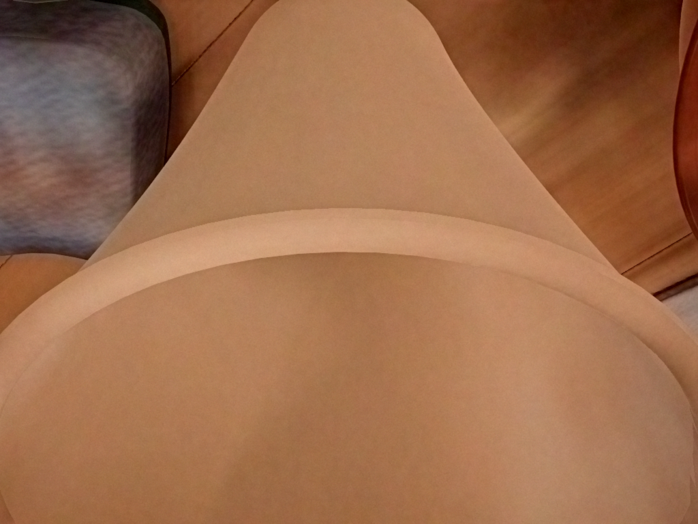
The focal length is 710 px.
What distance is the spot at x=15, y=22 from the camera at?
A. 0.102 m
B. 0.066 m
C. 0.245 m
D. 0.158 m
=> D
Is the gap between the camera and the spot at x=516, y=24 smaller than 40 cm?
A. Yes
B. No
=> A
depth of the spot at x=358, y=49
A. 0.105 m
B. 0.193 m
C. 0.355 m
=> A
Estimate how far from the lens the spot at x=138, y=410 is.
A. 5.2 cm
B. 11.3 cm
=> B
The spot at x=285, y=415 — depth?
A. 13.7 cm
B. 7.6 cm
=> A
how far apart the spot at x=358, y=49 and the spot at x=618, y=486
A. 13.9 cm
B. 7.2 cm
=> B
